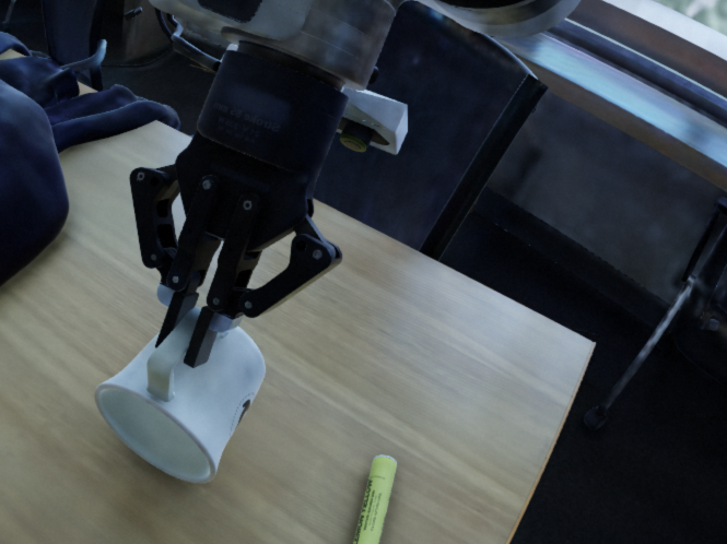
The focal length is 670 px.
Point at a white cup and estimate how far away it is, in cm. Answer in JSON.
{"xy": [175, 433], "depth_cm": 45.8}
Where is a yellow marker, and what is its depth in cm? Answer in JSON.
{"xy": [383, 483], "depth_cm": 45.7}
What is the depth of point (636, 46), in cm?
140.9
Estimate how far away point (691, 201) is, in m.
1.72
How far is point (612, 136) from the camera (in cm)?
184.0
